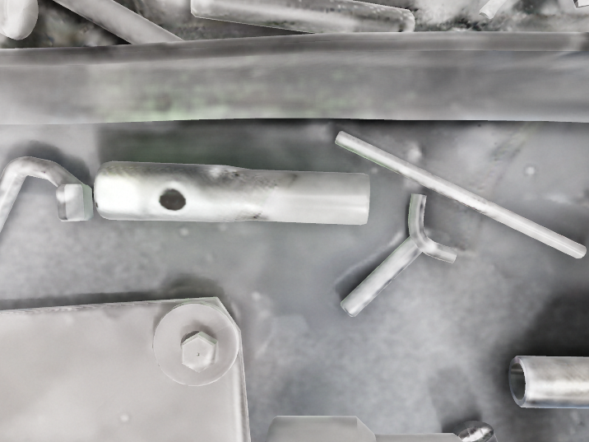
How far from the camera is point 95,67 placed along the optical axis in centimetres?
10.1

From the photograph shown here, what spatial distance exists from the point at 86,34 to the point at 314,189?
8.6 cm

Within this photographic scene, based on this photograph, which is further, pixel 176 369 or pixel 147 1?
pixel 176 369

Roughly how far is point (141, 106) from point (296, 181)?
5.7cm

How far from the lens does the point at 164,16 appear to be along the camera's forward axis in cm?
15.7

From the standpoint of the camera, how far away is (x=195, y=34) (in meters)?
0.154

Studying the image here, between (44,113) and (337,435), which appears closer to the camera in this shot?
(337,435)

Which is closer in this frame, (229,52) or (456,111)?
(229,52)

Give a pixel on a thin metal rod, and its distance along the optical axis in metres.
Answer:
(510, 218), 0.178 metres

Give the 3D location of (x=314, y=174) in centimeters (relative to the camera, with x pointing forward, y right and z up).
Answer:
(17.8, 0.8, 1.7)

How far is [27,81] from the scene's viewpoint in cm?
11.3

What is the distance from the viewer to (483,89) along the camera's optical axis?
116mm

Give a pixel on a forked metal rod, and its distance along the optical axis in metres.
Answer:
(390, 273), 0.183 metres

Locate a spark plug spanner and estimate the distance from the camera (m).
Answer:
(197, 202), 0.174 m

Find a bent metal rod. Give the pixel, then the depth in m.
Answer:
[16,174], 0.195 m

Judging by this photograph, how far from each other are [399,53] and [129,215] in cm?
12.3

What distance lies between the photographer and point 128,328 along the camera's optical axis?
0.643 ft

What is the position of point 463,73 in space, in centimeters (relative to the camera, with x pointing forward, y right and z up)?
(10.4, 3.7, 3.2)

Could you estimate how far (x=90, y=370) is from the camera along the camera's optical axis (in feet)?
0.648

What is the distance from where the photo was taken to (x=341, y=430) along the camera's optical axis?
9.6 centimetres

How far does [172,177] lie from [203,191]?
13 millimetres
